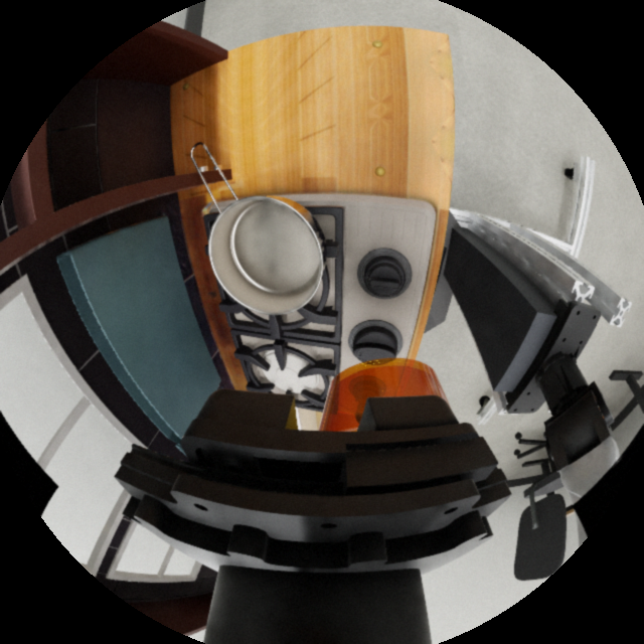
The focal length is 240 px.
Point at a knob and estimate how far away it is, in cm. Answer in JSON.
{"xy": [364, 340], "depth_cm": 24.7}
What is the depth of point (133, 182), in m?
0.154
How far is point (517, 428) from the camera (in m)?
1.145
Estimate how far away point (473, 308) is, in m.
0.391
